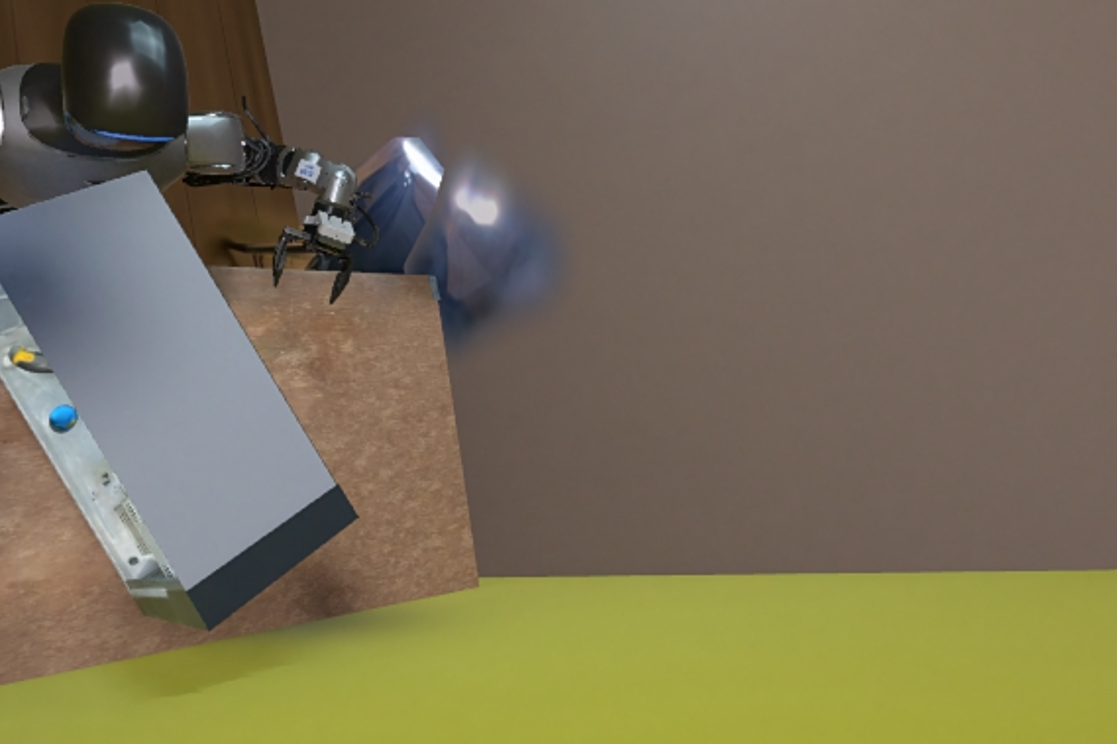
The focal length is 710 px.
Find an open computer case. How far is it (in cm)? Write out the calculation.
Position in the image: (165, 387)
Edge pixels: (33, 204), (264, 589)
Apparent size = √((264 − 33)² + (589 − 204)²) = 449 px
Physical size ≈ 43.1 cm
Distance = focal length × physical size ÷ apparent size = 710 × 43.1 ÷ 449 = 68.2 cm
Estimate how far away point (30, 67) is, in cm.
78.1
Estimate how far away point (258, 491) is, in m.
0.711
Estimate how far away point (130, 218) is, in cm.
72.9
